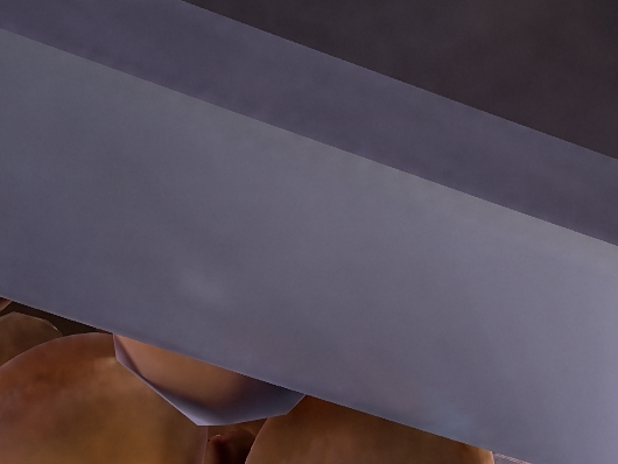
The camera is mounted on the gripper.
lens-to-pixel (213, 396) distance: 10 centimetres
Distance (pixel (82, 427), pixel (213, 396)): 3 centimetres
dist pixel (315, 448) to pixel (491, 459): 3 centimetres
measured depth of pixel (71, 406): 12 centimetres
Euclidean pixel (28, 462)–pixel (71, 406): 1 centimetre
pixel (130, 435) distance to camera: 12 centimetres
